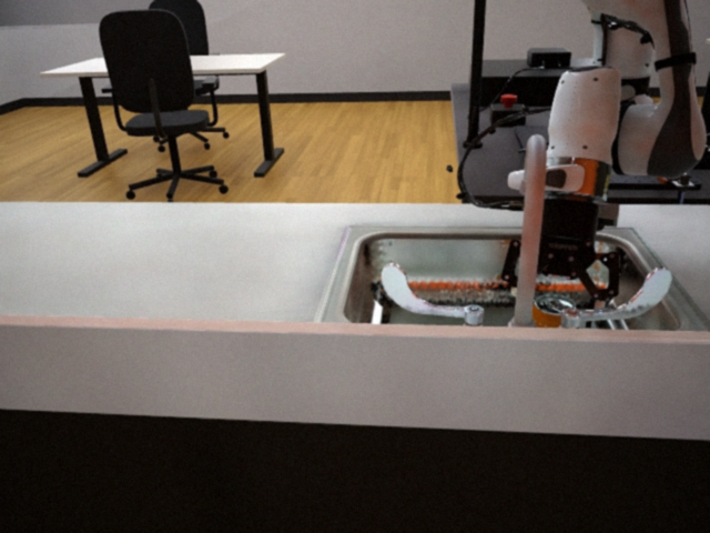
depth from camera for the faucet handle at pixel (473, 313)
(in cm) Just the number.
64.5
How far does the faucet spout at pixel (533, 162) lie from the point of view of this shot? (in cm) Just the number.
57.7
Find the depth of the spot at pixel (315, 380). (in cm) Just the number.
57.7
Not the pixel distance, the real one: how far is the spot at pixel (688, 474) from the faucet handle at pixel (473, 313)? (in cm) Just the number.
25.1
What's the depth of the spot at pixel (688, 474) in this frame? (in cm) Just the number.
57.7
The spot at pixel (592, 153) or the spot at pixel (190, 392): which one is farther away from the camera?
spot at pixel (592, 153)
The spot at pixel (561, 174) nearer to the lens than the spot at pixel (327, 475)? Yes or no?
No
